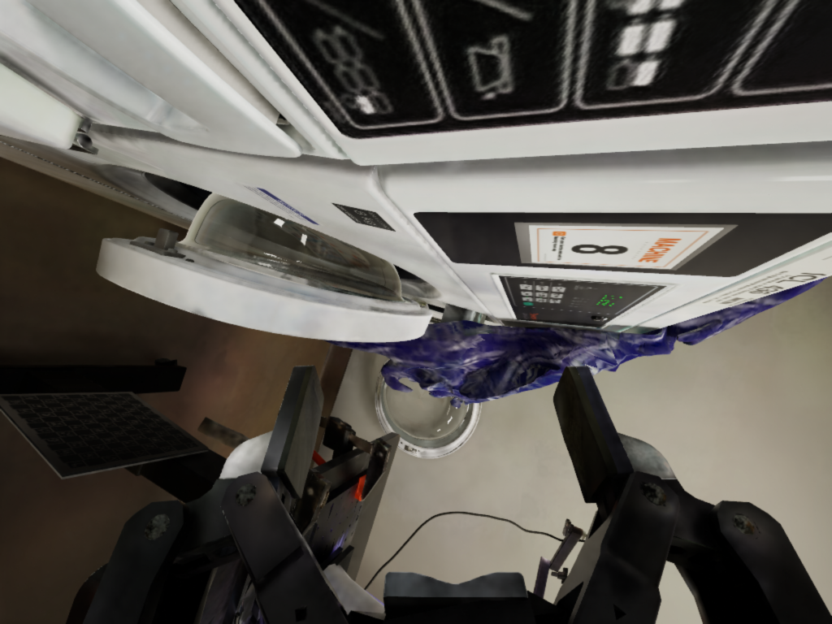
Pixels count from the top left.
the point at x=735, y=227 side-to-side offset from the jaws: 0.142 metres right
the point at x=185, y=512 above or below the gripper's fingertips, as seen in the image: below
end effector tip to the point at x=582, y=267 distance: 0.180 metres
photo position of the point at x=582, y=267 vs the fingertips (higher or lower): higher
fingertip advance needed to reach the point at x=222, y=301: 0.180 metres
